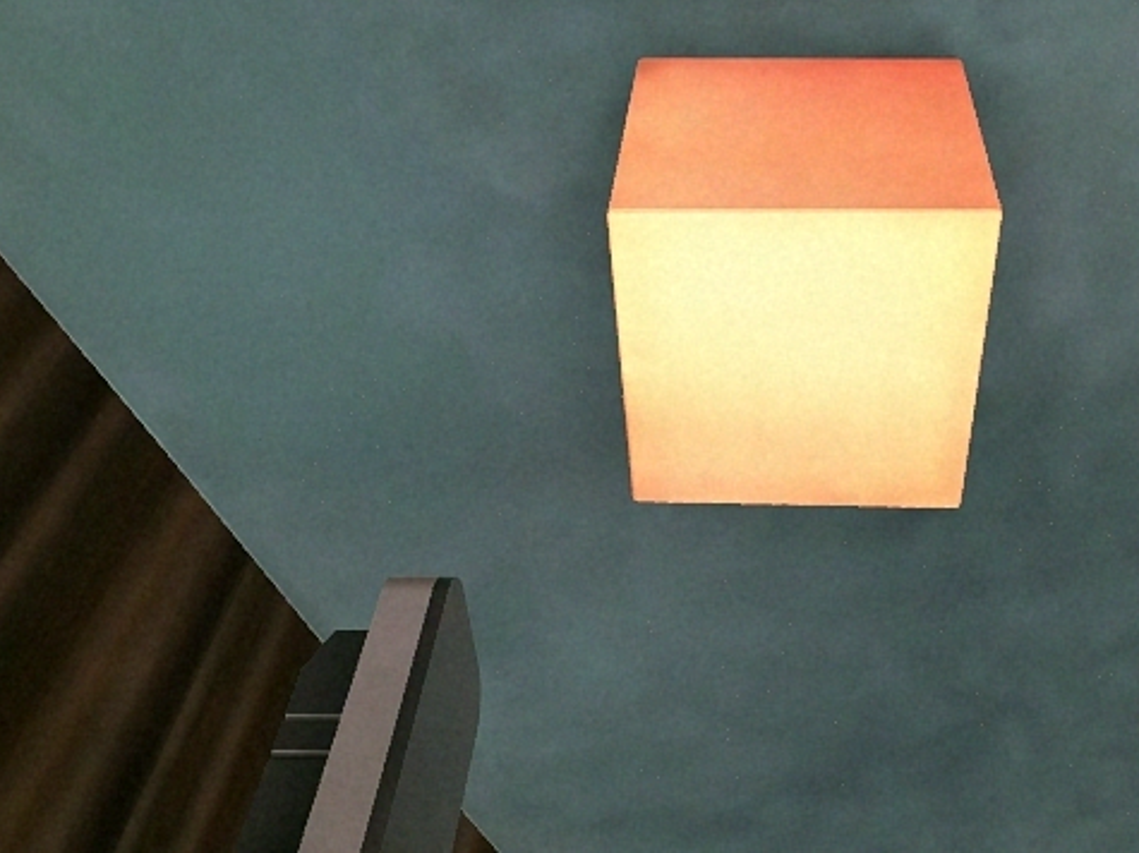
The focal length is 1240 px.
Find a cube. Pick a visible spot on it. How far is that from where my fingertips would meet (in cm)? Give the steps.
Where the fingertips would meet: at (825, 613), depth: about 13.5 cm
Cube: at (749, 315), depth: about 16.7 cm
Forward = object depth - fingertip depth = 16.7 - 13.5 = 3.2 cm
Right of the fingertips: about -0.8 cm
Down from the fingertips: about -3.5 cm
Distance = sqrt(forward^2 + right^2 + down^2) = sqrt(3.2^2 + (-0.8)^2 + (-3.5)^2) = 4.8 cm
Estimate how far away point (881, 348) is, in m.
0.17
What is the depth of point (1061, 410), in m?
0.24
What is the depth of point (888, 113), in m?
0.18
